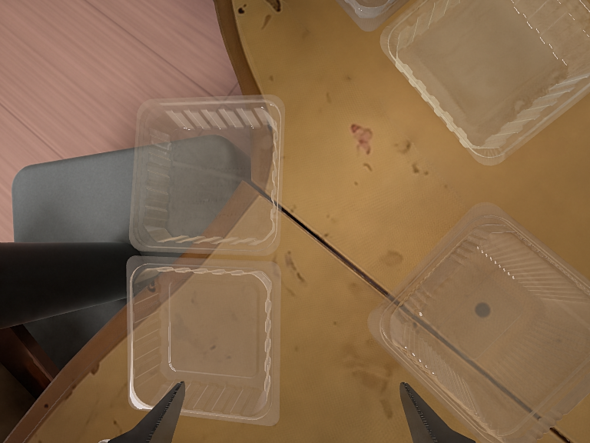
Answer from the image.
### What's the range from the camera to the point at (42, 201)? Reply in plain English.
About 84.7 cm from the camera.

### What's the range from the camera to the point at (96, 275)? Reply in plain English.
About 64.3 cm from the camera.

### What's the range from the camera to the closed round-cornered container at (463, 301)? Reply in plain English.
About 17.5 cm from the camera.

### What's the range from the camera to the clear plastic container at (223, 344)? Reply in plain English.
About 24.7 cm from the camera.

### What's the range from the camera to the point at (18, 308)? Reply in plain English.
About 50.0 cm from the camera.

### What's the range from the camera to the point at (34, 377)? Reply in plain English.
About 66.2 cm from the camera.

